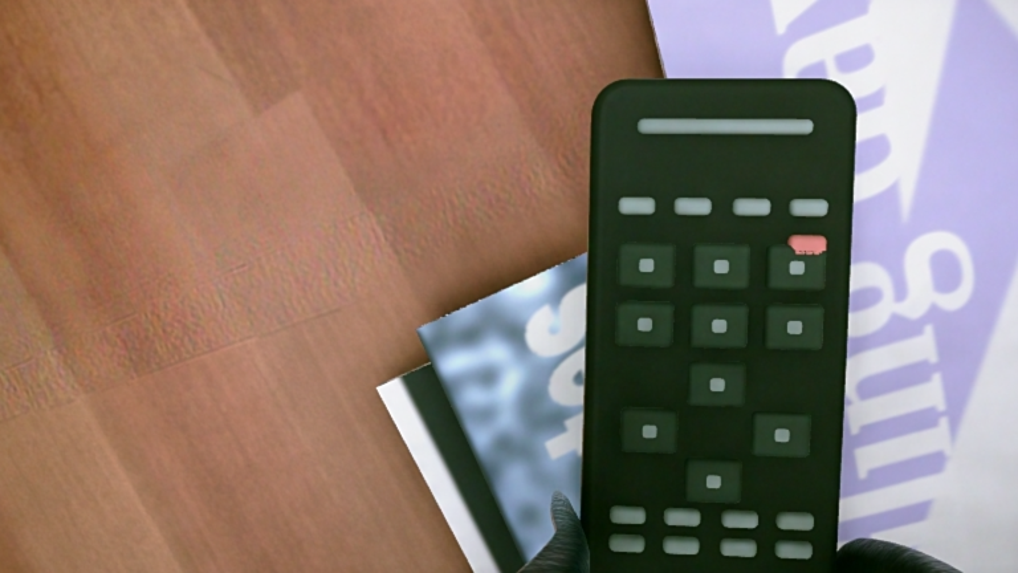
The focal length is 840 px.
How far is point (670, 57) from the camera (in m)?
0.18
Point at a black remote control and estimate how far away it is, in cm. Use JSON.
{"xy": [697, 377], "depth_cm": 13.8}
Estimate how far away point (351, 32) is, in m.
0.20
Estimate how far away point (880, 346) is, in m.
0.18
